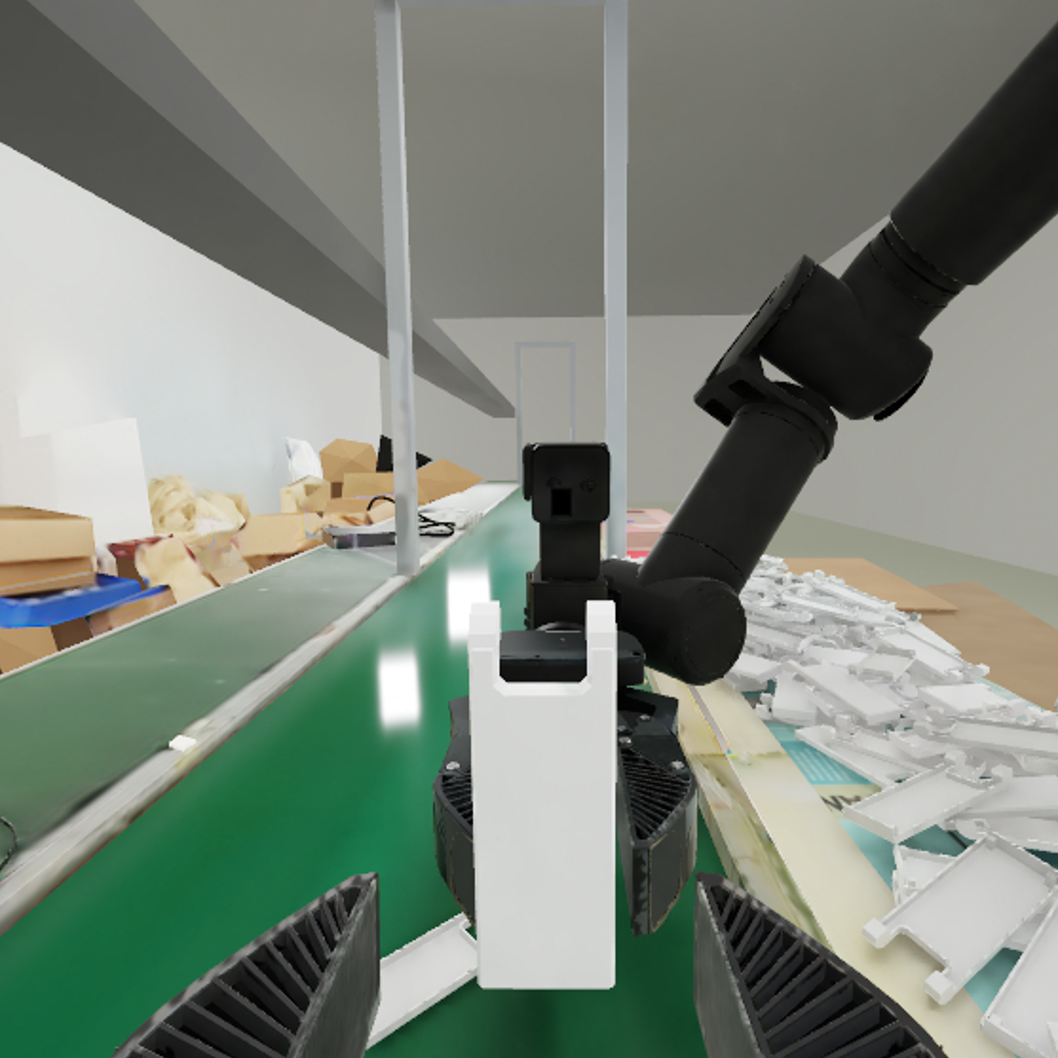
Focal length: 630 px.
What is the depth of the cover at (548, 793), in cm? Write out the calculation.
True span ≈ 3.7 cm
Edges: (473, 793), (614, 793)
Span in pixels = 614 - 473 = 141 px
Distance from the camera = focal length × true span / span in pixels = 630 × 3.7 / 141 = 16.5 cm
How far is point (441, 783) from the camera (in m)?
0.203
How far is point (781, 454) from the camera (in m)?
0.477
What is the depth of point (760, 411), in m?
0.495
